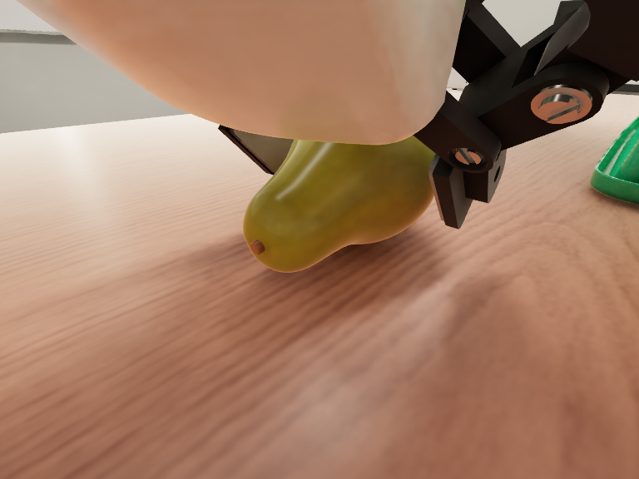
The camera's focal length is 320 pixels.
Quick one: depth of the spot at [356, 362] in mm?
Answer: approximately 93 mm
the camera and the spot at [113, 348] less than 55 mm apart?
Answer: no
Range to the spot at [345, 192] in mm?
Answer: approximately 109 mm
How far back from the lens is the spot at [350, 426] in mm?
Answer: approximately 77 mm
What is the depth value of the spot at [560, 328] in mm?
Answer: approximately 106 mm
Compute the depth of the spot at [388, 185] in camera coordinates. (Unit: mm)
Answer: approximately 114 mm
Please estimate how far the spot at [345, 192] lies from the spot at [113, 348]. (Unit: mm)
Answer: approximately 86 mm
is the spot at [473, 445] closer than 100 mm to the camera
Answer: yes
